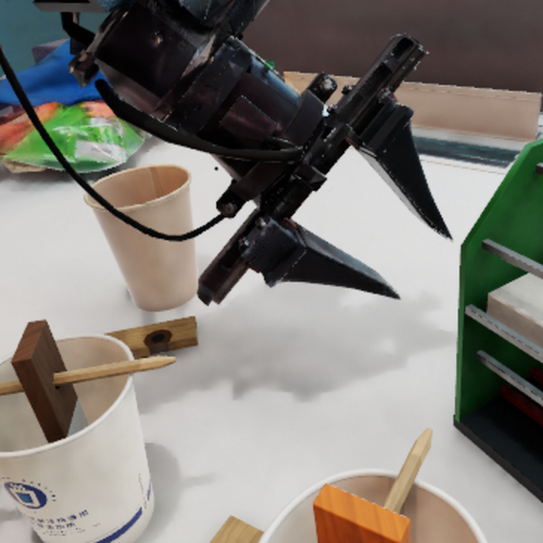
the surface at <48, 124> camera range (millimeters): 706
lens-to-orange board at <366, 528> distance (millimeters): 156
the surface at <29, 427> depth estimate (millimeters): 299
